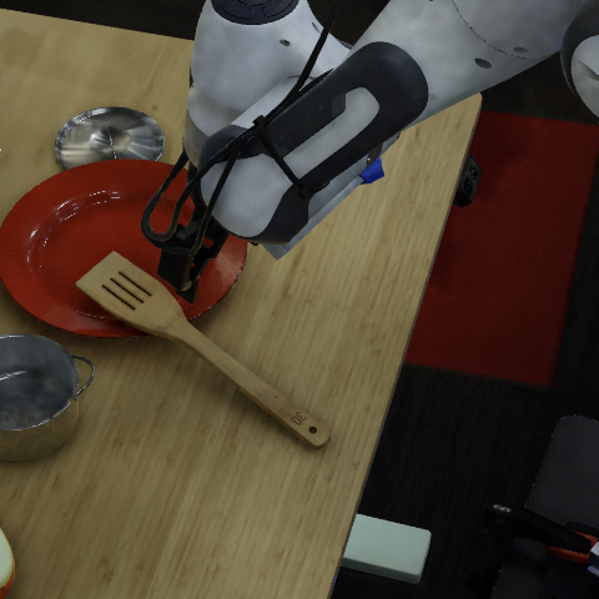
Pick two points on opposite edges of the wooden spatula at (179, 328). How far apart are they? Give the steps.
Actual span ≈ 29.6 cm
Opposite edges: (92, 268), (331, 433)
Span in pixels = √((331 − 92)² + (433 − 268)²) = 290 px
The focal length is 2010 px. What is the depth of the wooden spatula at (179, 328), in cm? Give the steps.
Depth = focal length × actual span ÷ span in pixels = 2010 × 29.6 ÷ 290 = 205.2 cm
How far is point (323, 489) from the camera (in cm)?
184.5
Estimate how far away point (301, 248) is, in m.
2.06
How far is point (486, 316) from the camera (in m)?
3.05
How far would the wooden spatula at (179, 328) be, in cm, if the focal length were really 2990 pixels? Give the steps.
Depth = focal length × actual span ÷ span in pixels = 2990 × 29.6 ÷ 290 = 305.2 cm
